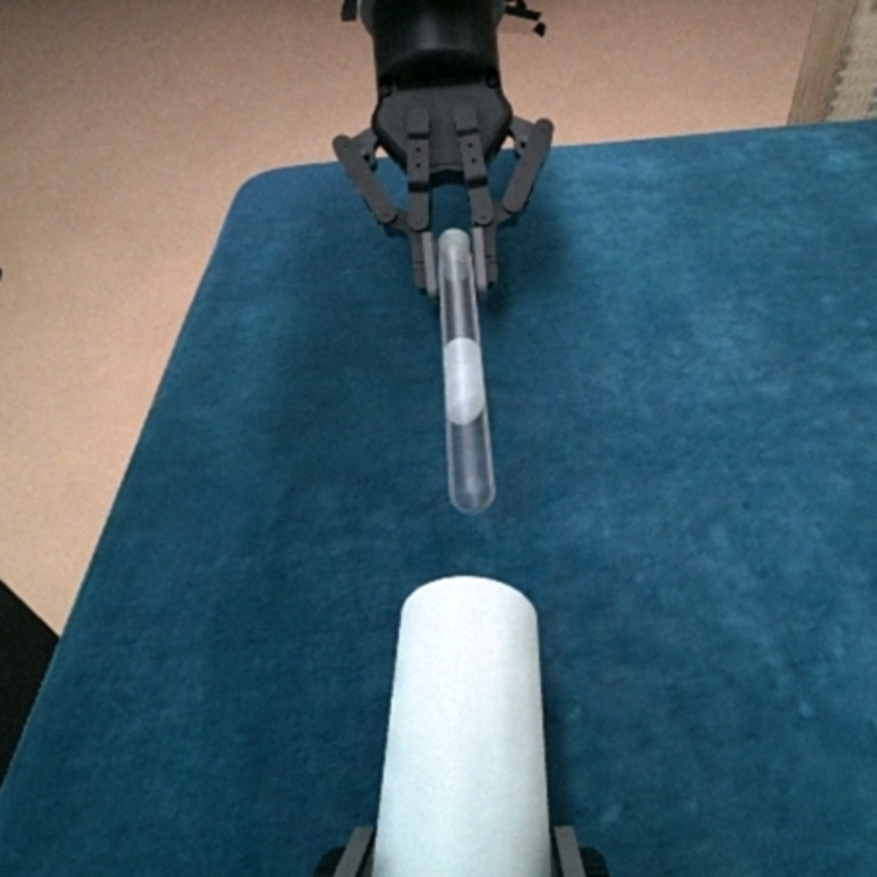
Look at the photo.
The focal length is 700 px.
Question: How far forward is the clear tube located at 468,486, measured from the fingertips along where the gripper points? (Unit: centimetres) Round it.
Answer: Around 11cm

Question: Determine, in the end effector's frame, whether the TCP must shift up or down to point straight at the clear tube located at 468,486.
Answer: Up

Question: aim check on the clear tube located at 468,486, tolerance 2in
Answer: No

